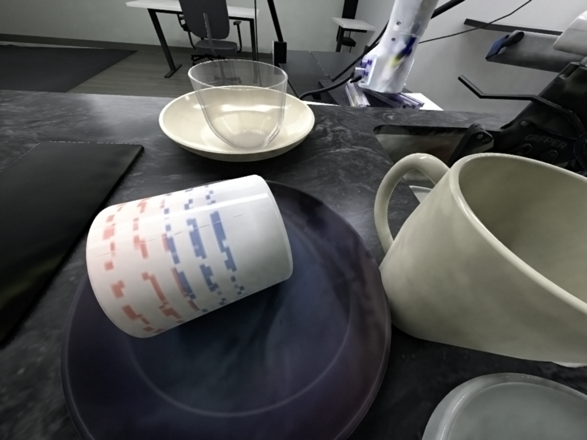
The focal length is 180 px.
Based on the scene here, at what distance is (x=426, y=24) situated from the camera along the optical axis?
1.663 ft

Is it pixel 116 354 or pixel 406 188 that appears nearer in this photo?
pixel 116 354

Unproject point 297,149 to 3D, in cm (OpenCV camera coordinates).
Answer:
(0.6, -11.4, 28.9)

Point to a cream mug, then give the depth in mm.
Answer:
(446,266), 79 mm

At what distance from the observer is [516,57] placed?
0.215 m

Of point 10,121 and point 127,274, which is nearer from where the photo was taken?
point 127,274

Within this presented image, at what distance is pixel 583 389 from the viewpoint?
0.131m

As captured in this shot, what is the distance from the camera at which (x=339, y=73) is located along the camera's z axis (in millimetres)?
971

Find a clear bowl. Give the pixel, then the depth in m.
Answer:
[257, 95], 0.184 m

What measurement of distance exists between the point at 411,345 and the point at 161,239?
188mm

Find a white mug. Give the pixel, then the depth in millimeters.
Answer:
(233,230), 93 millimeters

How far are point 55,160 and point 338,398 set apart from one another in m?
0.394

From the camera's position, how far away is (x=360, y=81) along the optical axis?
2.110 feet

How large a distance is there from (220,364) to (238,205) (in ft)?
0.348

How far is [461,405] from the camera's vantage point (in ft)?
0.262

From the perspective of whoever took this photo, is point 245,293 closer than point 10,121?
Yes

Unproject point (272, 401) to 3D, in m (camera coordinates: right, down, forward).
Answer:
(-0.013, 0.109, 0.107)

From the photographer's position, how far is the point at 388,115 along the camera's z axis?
0.395m

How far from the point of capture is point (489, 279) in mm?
65

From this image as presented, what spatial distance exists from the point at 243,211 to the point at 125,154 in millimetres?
262
